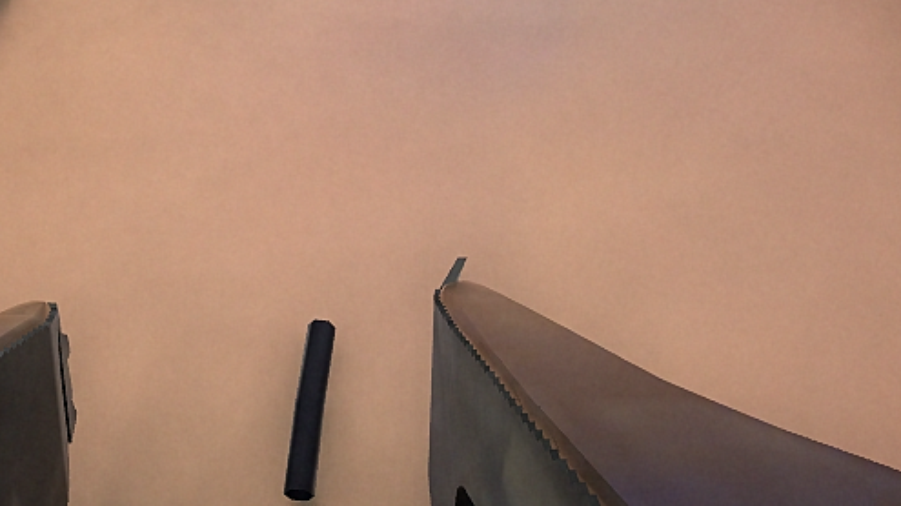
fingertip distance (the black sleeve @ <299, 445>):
15 mm
